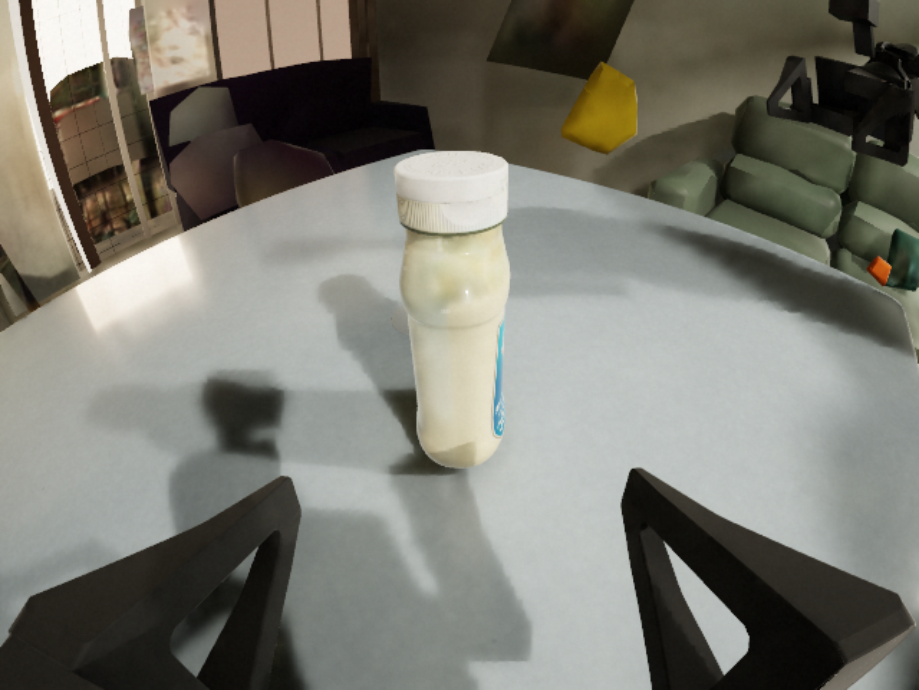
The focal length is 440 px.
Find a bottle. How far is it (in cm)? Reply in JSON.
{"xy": [450, 309], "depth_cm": 15.0}
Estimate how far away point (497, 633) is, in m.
0.145
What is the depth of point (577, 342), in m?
0.286
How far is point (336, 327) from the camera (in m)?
0.309
